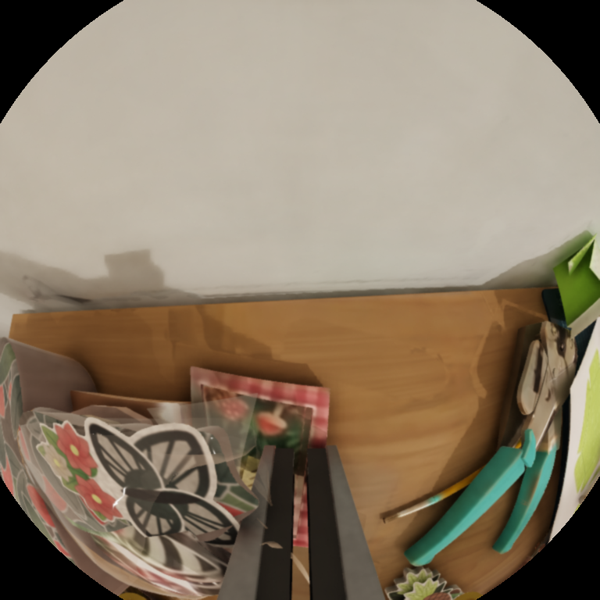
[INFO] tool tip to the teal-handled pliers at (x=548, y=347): 16.5 centimetres
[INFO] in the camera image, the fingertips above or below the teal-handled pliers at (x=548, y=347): below
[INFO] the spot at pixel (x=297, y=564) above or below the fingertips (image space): below
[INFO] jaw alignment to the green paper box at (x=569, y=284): 19.8 centimetres right, 7.9 centimetres up
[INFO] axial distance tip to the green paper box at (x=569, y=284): 2.2 centimetres
